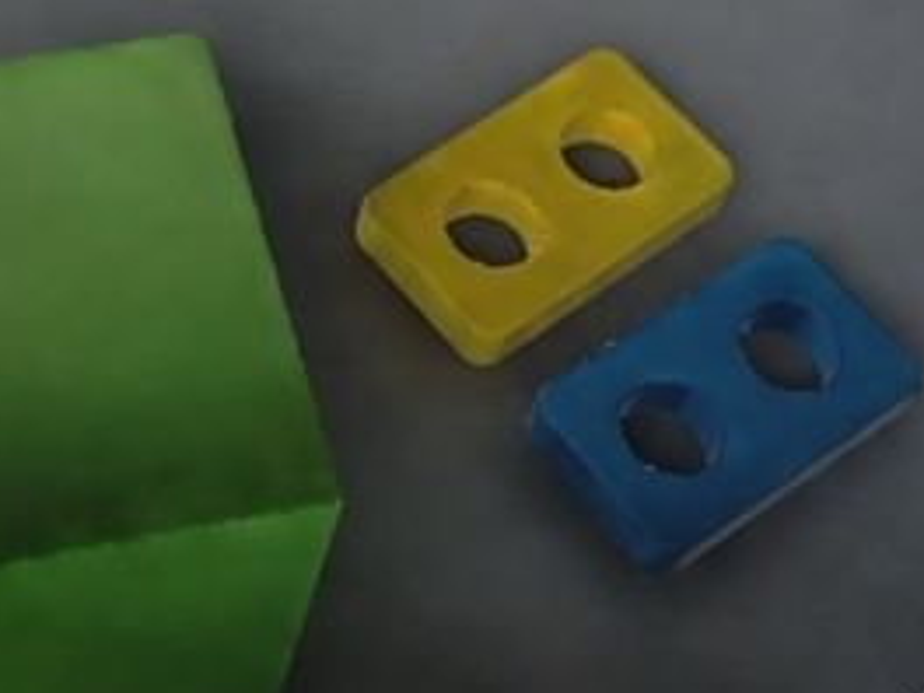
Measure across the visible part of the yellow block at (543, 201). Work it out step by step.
Physical size ≈ 2.7 cm
Edges: (486, 117), (604, 290)
Size in the image = sqrt((604 - 486)^2 + (290 - 117)^2) = 209 px
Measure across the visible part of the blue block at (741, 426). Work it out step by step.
Physical size ≈ 2.7 cm
Edges: (660, 311), (787, 490)
Size in the image = sqrt((787 - 660)^2 + (490 - 311)^2) = 219 px
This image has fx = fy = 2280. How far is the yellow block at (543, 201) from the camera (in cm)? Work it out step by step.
Distance = focal length * physical size / size in the image = 2280 * 2.7 / 209 = 29.5 cm
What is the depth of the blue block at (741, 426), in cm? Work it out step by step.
Distance = focal length * physical size / size in the image = 2280 * 2.7 / 219 = 28.1 cm
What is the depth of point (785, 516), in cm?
27.8
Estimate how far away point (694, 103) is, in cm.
30.9
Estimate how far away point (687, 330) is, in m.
0.28
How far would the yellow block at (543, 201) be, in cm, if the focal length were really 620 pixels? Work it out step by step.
Distance = focal length * physical size / size in the image = 620 * 2.7 / 209 = 8.0 cm
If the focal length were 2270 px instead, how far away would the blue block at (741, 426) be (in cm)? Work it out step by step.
Distance = focal length * physical size / size in the image = 2270 * 2.7 / 219 = 28.0 cm
